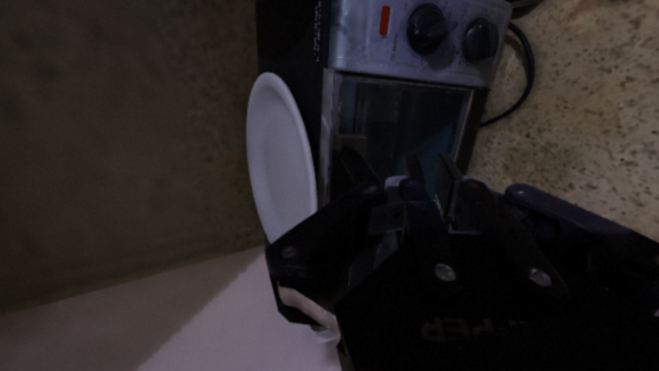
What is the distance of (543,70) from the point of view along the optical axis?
254 millimetres

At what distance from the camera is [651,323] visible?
0.190 feet

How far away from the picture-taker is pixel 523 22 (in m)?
0.264

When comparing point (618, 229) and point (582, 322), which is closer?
point (582, 322)

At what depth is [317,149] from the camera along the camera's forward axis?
0.257m

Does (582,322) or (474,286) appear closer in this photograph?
(582,322)

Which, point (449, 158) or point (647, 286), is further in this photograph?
point (449, 158)

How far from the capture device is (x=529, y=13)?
0.258 m

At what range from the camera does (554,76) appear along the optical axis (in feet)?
0.810

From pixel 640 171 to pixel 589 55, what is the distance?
11.4 centimetres

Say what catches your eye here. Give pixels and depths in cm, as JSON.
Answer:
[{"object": "white plate", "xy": [295, 195], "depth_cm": 31.9}]

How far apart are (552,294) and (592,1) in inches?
12.04

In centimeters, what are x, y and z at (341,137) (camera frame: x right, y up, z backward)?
(1.3, 4.1, -23.2)

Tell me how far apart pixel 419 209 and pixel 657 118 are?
0.858 feet

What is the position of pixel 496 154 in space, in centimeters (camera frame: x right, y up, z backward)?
(20.8, 3.8, -31.1)

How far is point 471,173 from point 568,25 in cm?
18.1

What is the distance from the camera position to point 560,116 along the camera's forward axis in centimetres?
24.6

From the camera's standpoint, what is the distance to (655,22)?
0.182 meters
